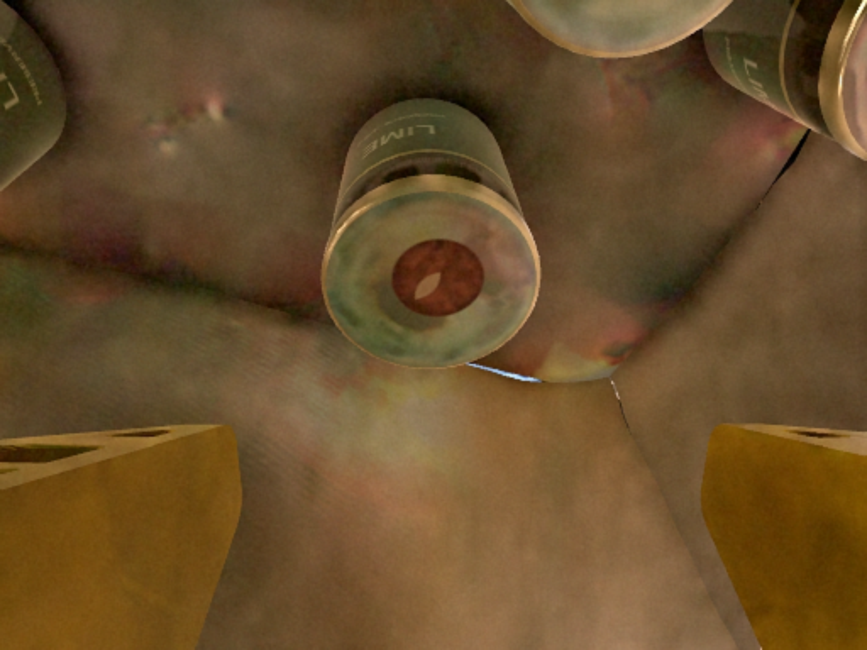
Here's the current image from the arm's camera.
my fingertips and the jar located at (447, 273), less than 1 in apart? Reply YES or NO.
NO

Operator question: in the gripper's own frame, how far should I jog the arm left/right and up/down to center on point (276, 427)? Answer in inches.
left 2.0 / down 1.6

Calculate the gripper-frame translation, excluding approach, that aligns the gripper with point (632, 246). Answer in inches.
right 2.5 / up 0.3

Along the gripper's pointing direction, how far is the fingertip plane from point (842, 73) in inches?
1.7

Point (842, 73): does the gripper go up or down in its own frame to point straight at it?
up

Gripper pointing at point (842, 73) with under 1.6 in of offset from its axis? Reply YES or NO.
NO

